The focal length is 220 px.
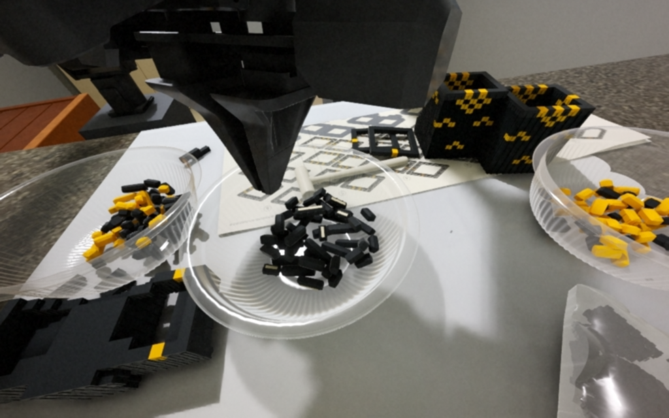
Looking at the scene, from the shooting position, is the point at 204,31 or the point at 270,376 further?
the point at 270,376

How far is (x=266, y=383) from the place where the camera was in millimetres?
146

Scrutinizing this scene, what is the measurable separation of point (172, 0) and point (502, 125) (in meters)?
0.281

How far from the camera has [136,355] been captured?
12.8cm

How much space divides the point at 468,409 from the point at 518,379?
39mm

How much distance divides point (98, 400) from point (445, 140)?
372 mm

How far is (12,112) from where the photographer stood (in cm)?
108.4

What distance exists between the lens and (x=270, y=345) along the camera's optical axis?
16.0 cm

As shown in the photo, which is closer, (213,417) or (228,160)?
(213,417)

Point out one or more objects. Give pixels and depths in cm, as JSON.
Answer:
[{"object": "printed guide sheet", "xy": [441, 169], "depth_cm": 27.2}]

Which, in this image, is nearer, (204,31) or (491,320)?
(204,31)

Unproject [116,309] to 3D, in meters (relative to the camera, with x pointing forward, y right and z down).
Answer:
(0.145, -0.142, 0.066)

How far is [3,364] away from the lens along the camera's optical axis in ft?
0.463

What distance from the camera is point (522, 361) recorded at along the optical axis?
147 millimetres

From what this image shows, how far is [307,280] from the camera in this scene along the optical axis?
0.180 m

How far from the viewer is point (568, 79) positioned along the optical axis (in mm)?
426

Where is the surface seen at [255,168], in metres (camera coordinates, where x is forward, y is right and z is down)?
(0.146, -0.052, -0.027)

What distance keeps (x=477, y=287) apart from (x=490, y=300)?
11 millimetres
